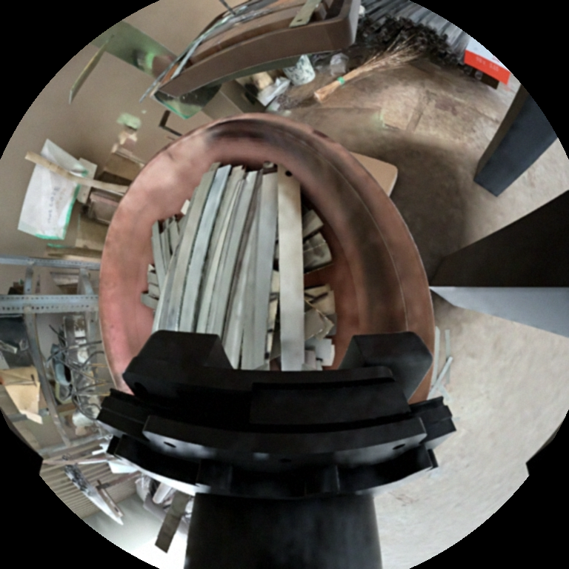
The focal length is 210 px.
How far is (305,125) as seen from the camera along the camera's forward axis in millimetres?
123

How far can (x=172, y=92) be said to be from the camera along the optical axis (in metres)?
0.228

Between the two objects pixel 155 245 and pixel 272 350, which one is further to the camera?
pixel 155 245

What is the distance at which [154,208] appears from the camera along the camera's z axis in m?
0.284

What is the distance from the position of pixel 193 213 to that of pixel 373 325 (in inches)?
8.21

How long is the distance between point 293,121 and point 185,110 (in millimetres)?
527

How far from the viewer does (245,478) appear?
30 millimetres

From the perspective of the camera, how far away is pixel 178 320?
20.6 cm

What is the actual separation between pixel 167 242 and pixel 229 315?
0.172 meters

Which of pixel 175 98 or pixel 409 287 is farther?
pixel 175 98

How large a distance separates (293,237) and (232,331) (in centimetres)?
9.9

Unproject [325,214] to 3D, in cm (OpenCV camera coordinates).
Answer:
(3.5, -6.0, 17.5)

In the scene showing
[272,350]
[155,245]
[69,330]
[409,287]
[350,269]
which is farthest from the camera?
[69,330]

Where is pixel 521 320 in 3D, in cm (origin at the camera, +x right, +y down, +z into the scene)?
(45.1, 6.8, 22.0)

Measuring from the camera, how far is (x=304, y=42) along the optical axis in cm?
12.6

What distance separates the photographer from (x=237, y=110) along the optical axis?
0.542 metres

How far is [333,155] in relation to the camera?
11.3cm
